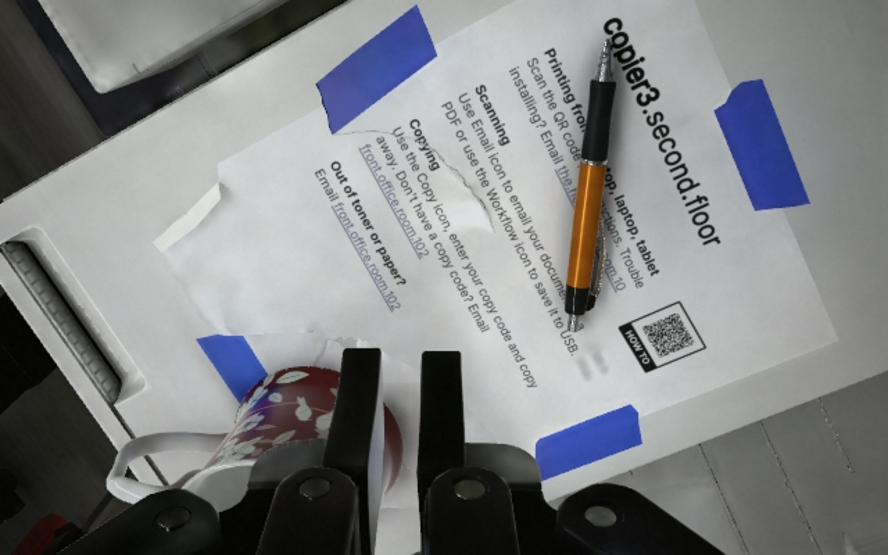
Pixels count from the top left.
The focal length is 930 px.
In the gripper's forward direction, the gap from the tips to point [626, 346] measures 25.2 centimetres.
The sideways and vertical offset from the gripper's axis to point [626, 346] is 9.8 centimetres to the right and 13.5 centimetres down.
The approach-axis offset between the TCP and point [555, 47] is 26.9 centimetres.
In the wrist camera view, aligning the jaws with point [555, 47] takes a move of 5.7 centimetres to the right and 0.9 centimetres up.
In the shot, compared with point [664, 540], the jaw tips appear higher.
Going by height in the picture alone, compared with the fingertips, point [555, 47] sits higher.
